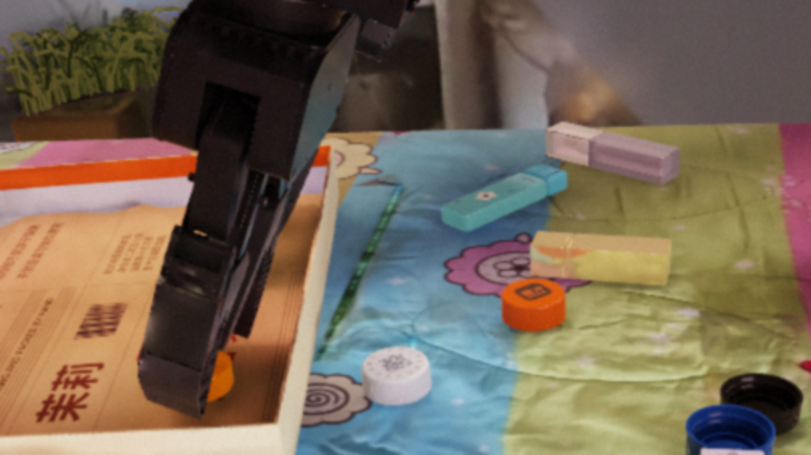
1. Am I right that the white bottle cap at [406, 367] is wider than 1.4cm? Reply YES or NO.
YES.
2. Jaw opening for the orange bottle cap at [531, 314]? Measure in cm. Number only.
3.0
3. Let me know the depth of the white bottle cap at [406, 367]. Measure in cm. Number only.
49.3
